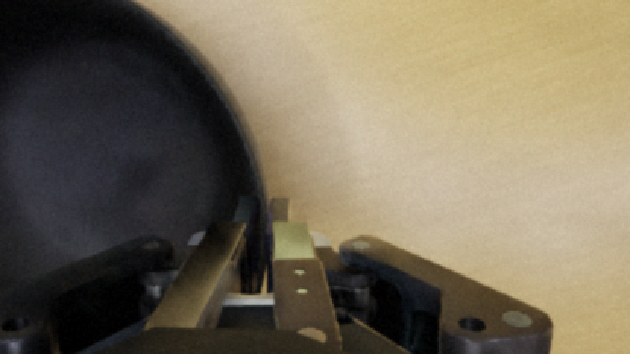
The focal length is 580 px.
Query: the depth at point (386, 283) in centimetres?
Result: 16.0 cm.
Query: From where the camera stands, is point (187, 60) or point (138, 166) closer?
Result: Point (187, 60).
Query: Estimate, in the real 3D scene, the distance from point (187, 60) to point (234, 300). (Unit: centimetres)
Result: 12.0 cm.
Query: How far are point (386, 283) and point (284, 78) from each other in centimetres?
Result: 11.5 cm.
Query: How far is point (296, 300) from point (138, 166) in centimetres?
Result: 16.0 cm.
Query: Depth check: which is nearer the camera, point (296, 300) or point (284, 78)?
Result: Point (296, 300).
